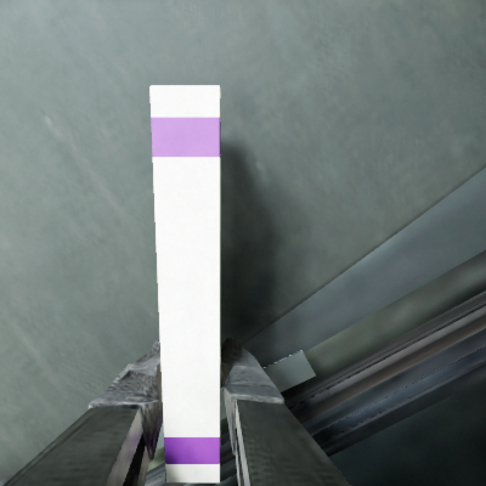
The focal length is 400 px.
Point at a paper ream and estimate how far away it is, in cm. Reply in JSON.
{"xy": [192, 350], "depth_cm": 9.4}
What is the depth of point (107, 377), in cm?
17.3
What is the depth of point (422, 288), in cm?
16.3
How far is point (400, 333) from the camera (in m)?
0.168
